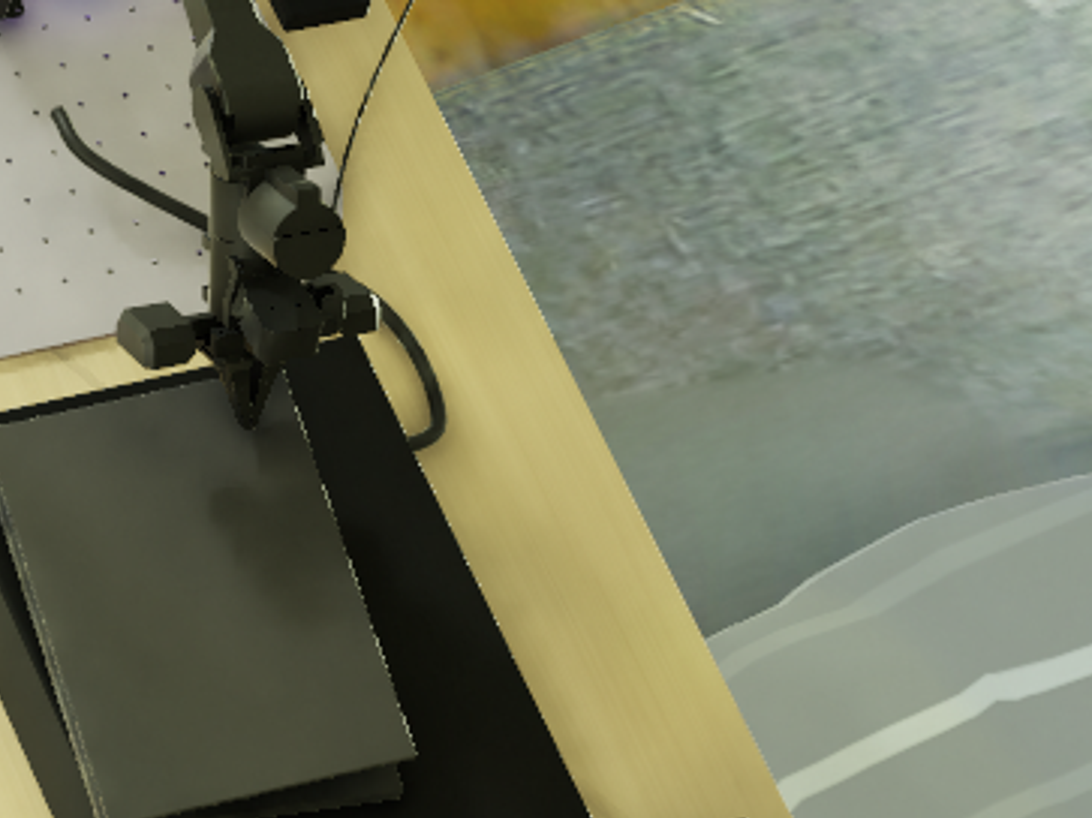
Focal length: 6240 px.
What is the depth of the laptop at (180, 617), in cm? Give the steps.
Real size ≈ 23.6 cm
Endpoints: (45, 661), (351, 563)
Apparent size = √((351 - 45)² + (661 - 563)²) = 321 px
Distance = focal length · real size / apparent size = 6240 · 23.6 / 321 = 458.8 cm
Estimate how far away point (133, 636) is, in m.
4.480
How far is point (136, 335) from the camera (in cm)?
447.1
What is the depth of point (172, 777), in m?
4.430
